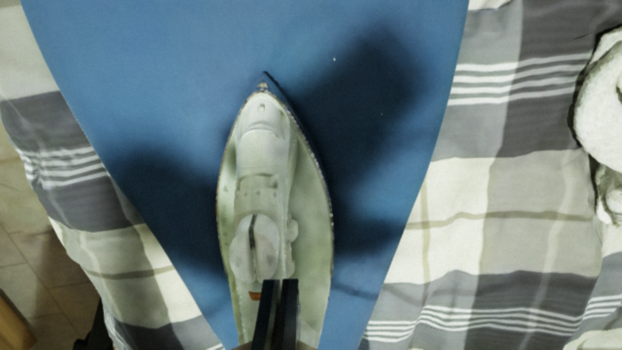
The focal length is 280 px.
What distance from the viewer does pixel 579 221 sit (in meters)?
0.31

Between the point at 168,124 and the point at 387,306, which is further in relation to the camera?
the point at 387,306

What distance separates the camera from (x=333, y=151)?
10.34 inches

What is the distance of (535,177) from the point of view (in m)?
0.31

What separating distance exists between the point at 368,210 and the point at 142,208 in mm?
232

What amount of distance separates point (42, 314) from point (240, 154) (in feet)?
5.83

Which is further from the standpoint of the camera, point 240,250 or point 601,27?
point 601,27

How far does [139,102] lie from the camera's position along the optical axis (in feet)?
0.78

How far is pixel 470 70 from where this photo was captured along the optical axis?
267 millimetres

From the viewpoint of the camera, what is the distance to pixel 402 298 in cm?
35.7

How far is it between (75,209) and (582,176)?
1.808 ft

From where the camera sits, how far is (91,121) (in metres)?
0.24

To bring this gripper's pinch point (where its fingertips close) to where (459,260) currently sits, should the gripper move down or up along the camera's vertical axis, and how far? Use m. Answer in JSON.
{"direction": "down", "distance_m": 0.060}

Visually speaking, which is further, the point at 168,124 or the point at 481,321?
the point at 481,321

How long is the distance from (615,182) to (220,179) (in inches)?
15.40

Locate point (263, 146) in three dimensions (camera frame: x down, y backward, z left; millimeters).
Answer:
(-19, -187, 32)

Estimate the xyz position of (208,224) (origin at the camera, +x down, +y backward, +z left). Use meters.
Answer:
(0.051, -0.288, 0.107)

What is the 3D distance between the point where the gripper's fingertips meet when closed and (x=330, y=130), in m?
0.17

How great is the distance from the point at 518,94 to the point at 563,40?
0.179ft

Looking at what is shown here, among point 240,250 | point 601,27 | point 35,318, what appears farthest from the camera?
point 35,318

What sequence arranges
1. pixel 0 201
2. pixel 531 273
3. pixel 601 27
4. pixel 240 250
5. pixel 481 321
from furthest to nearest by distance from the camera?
pixel 0 201 > pixel 481 321 > pixel 531 273 > pixel 601 27 > pixel 240 250

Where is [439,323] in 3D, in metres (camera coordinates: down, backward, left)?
(0.209, -0.389, -0.181)

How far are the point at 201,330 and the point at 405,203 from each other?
0.32m

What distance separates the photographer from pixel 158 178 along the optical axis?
0.27m

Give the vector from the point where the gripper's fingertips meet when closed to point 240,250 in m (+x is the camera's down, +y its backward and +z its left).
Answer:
(-0.008, -0.034, 0.027)

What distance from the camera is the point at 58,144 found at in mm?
282

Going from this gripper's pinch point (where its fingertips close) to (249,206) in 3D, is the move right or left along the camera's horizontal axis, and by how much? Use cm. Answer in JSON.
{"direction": "left", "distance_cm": 2.5}
